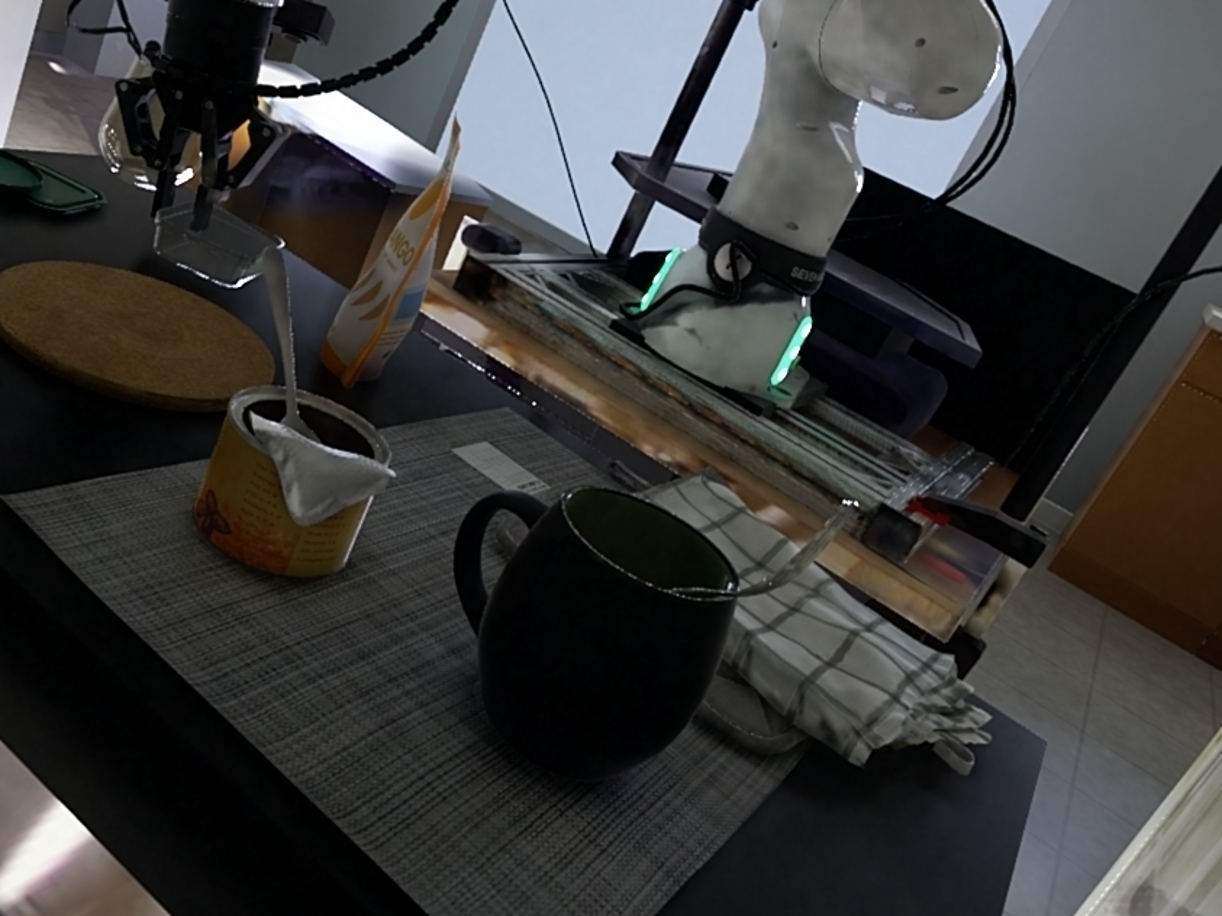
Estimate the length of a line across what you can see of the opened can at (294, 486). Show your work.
True size ≈ 8.1 cm
Opposite edges: (211, 457), (366, 511)
Size in the image = √((366 - 211)² + (511 - 457)²) = 164 px
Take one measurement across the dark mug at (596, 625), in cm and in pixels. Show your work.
True size ≈ 13.0 cm
Opposite edges: (596, 487), (596, 780)
Size in the image = 780 - 487 = 293 px
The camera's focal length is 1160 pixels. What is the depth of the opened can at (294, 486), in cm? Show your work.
Distance = focal length × true size / size in the image = 1160 × 8.1 / 164 = 57.3 cm
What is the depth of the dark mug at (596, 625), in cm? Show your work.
Distance = focal length × true size / size in the image = 1160 × 13.0 / 293 = 51.5 cm
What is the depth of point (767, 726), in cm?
61.5
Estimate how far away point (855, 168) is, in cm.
104.4
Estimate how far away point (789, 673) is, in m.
0.627
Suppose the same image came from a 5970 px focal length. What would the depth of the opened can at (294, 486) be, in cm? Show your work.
Distance = focal length × true size / size in the image = 5970 × 8.1 / 164 = 294.9 cm
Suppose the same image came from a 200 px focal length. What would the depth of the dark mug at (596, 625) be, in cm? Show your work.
Distance = focal length × true size / size in the image = 200 × 13.0 / 293 = 8.9 cm
